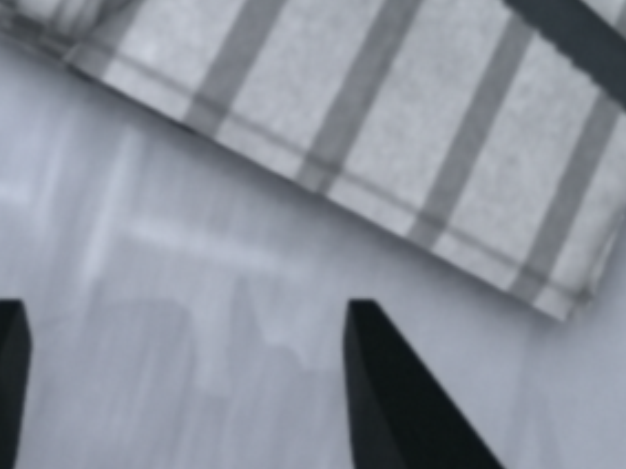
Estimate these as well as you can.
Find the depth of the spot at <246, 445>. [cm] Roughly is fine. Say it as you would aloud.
Eighteen centimetres.
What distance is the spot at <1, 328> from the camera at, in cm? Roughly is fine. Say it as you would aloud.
Ten centimetres.
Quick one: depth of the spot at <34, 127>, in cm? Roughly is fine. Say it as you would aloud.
Eighteen centimetres.
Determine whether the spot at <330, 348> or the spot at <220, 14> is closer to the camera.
The spot at <220, 14>.
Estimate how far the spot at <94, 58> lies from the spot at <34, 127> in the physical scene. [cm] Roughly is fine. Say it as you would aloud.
Three centimetres.
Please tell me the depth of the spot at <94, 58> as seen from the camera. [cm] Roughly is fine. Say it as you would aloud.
Sixteen centimetres.
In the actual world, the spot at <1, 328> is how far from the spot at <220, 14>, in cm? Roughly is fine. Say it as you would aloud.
Nine centimetres.
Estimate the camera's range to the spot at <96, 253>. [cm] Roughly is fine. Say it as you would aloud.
Eighteen centimetres.
